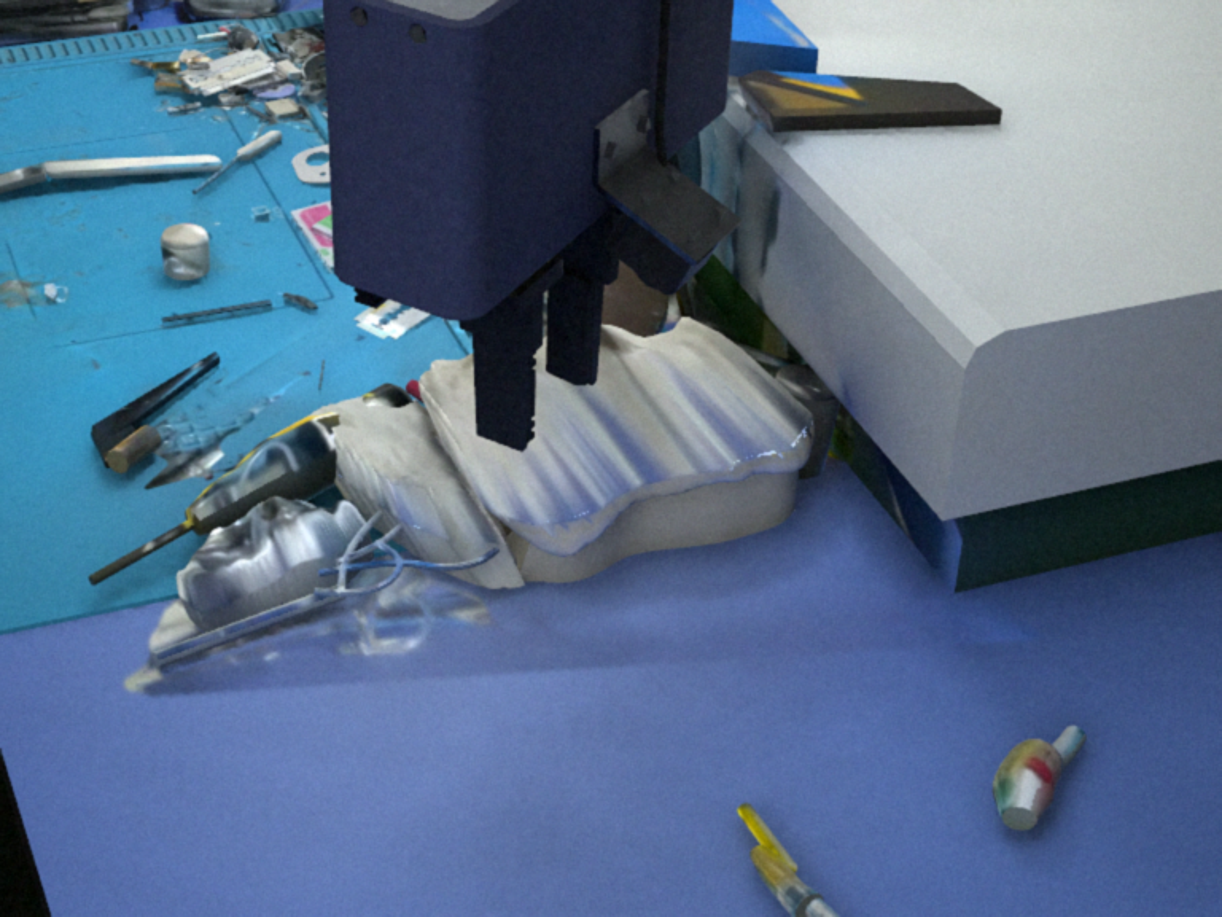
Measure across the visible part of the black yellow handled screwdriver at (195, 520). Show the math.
Real span ≈ 9.3 cm
Edge pixels: (89, 579), (334, 443)
Apparent span = √((334 - 89)² + (579 - 443)²) = 280 px
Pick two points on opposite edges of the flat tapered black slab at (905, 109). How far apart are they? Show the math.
Real span ≈ 8.8 cm
Edge pixels: (743, 99), (1000, 115)
Apparent span = √((1000 - 743)² + (115 - 99)²) = 257 px
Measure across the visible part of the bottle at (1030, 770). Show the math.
Real span ≈ 1.6 cm
Edge pixels: (1005, 756), (1056, 784)
Apparent span = √((1056 - 1005)² + (784 - 756)²) = 58 px
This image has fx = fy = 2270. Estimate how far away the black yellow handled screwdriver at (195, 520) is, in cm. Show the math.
Depth = focal length × real span / apparent span = 2270 × 9.3 / 280 = 75.4 cm
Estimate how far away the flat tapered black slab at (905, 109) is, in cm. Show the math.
Depth = focal length × real span / apparent span = 2270 × 8.8 / 257 = 77.7 cm
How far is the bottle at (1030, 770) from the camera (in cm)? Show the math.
Depth = focal length × real span / apparent span = 2270 × 1.6 / 58 = 62.6 cm
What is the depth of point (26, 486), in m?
0.778
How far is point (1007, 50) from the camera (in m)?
0.827
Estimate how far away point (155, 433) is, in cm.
79.2
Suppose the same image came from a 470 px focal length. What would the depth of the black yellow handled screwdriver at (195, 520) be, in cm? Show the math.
Depth = focal length × real span / apparent span = 470 × 9.3 / 280 = 15.6 cm
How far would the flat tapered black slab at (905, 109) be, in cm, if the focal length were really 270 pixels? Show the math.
Depth = focal length × real span / apparent span = 270 × 8.8 / 257 = 9.2 cm
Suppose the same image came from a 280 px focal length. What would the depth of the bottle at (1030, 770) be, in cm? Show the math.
Depth = focal length × real span / apparent span = 280 × 1.6 / 58 = 7.7 cm
